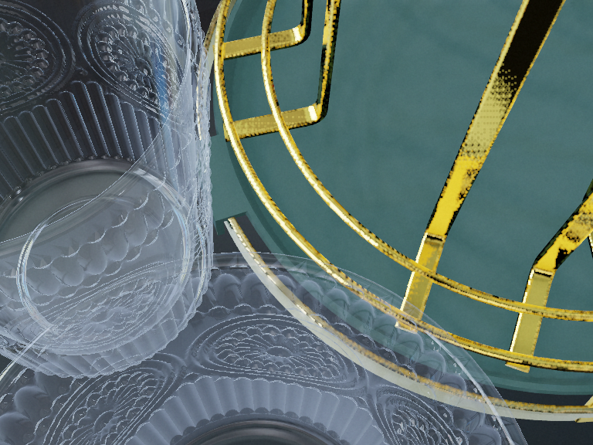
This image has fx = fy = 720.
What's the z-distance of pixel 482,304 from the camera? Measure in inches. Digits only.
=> 7.9
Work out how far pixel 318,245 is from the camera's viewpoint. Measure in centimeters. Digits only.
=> 20.8
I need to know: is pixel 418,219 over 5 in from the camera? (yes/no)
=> Yes
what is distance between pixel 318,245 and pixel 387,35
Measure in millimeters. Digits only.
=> 81
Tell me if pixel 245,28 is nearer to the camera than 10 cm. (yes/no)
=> No
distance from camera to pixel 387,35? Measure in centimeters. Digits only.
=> 24.1
